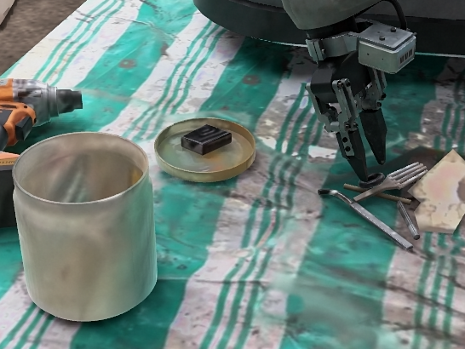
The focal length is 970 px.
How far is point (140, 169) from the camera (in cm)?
85.5
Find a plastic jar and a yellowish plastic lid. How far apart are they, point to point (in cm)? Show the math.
Plastic jar: pixel (74, 211), depth ≈ 77.6 cm
Yellowish plastic lid: pixel (169, 142), depth ≈ 108.3 cm
Difference across the image ≈ 6.8 cm
Depth difference = 108.3 − 77.6 = 30.7 cm
Total distance = √(difference across the image² + depth difference²) = √(6.8² + 30.7²) = 31.4 cm
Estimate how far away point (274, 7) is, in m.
1.168
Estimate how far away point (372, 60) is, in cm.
91.4
